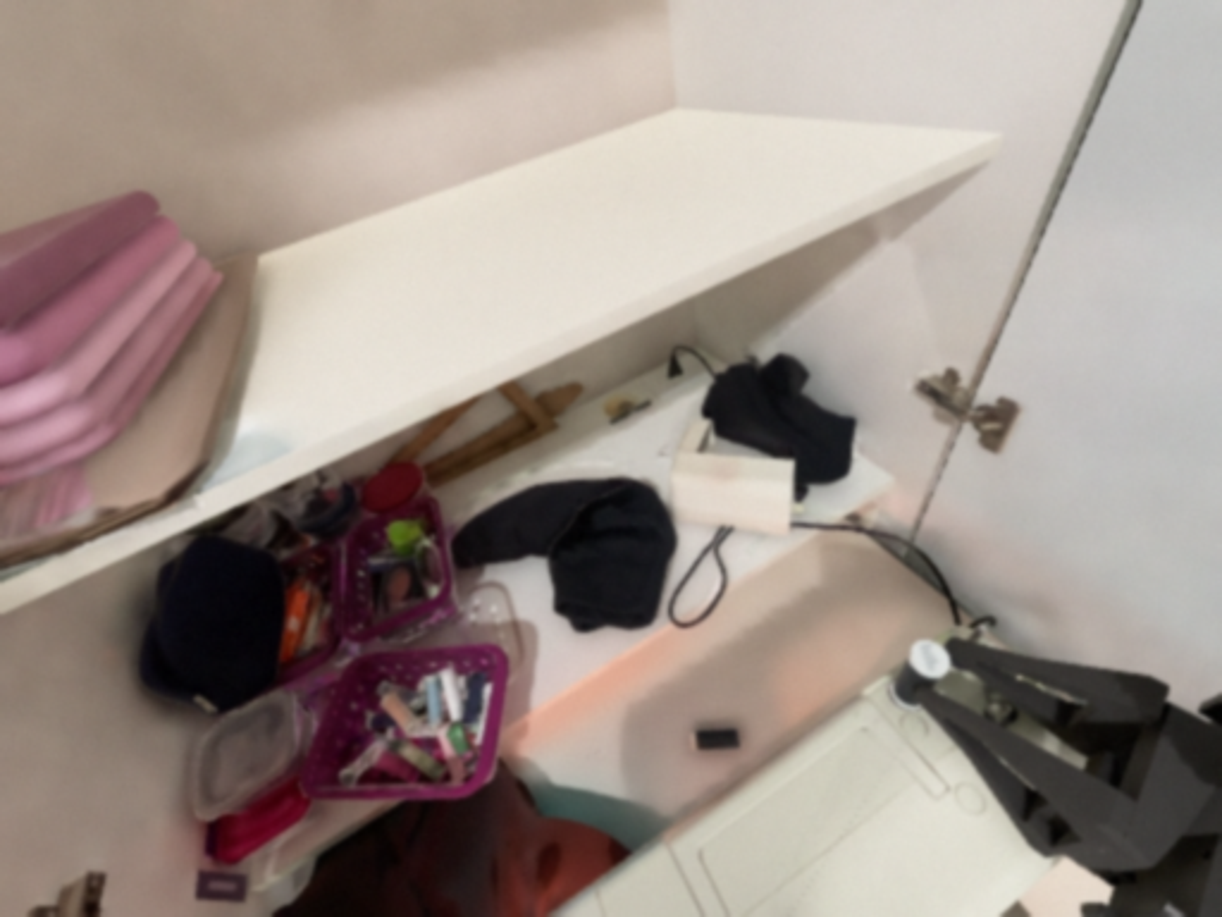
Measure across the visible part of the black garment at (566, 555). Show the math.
True span ≈ 31.6 cm
Opposite edges: (453, 561), (675, 550)
Span in pixels = √((675 - 453)² + (561 - 550)²) = 222 px
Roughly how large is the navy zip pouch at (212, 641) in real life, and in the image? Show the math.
True span ≈ 20.8 cm
Opposite edges: (197, 708), (237, 539)
Span in pixels = √((237 - 197)² + (708 - 539)²) = 174 px
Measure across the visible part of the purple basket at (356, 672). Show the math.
True span ≈ 14.2 cm
Opposite edges: (404, 649), (404, 799)
Span in pixels = 799 - 649 = 150 px
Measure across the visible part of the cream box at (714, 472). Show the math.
True span ≈ 15.9 cm
Opposite edges: (670, 466), (794, 484)
Span in pixels = √((794 - 670)² + (484 - 466)²) = 125 px
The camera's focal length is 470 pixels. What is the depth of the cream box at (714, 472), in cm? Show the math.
Depth = focal length · true span / span in pixels = 470 · 15.9 / 125 = 59.8 cm
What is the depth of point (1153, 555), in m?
0.395
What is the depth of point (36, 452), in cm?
24.8
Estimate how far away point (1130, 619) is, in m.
0.437
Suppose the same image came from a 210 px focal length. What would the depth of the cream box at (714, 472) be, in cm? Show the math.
Depth = focal length · true span / span in pixels = 210 · 15.9 / 125 = 26.7 cm
